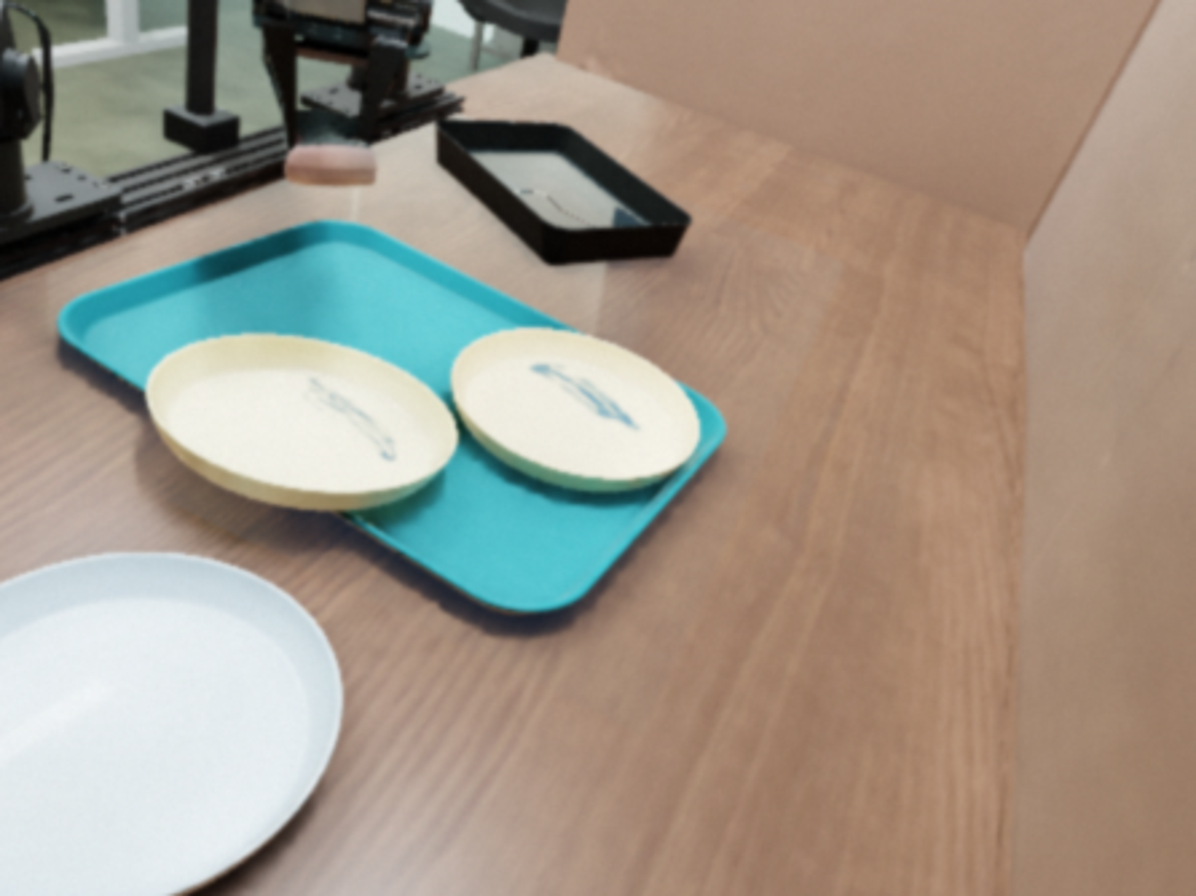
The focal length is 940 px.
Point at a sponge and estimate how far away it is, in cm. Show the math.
Location: (320, 159)
Opposite edges: (294, 146), (372, 151)
Span in the image = √((372 − 294)² + (151 − 146)²) = 78 px
True span ≈ 4.5 cm
Distance from the camera = focal length × true span ÷ span in the image = 940 × 4.5 ÷ 78 = 54.2 cm
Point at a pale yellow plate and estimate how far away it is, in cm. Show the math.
Location: (567, 435)
Opposite edges: (453, 371), (691, 450)
Span in the image = √((691 − 453)² + (450 − 371)²) = 251 px
True span ≈ 18.1 cm
Distance from the camera = focal length × true span ÷ span in the image = 940 × 18.1 ÷ 251 = 67.8 cm
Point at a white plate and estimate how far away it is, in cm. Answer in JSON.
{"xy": [151, 663], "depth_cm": 44.4}
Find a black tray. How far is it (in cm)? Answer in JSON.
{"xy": [526, 175], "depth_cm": 105.2}
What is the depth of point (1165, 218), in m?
0.739
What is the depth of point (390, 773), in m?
0.434
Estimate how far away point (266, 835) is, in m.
0.373
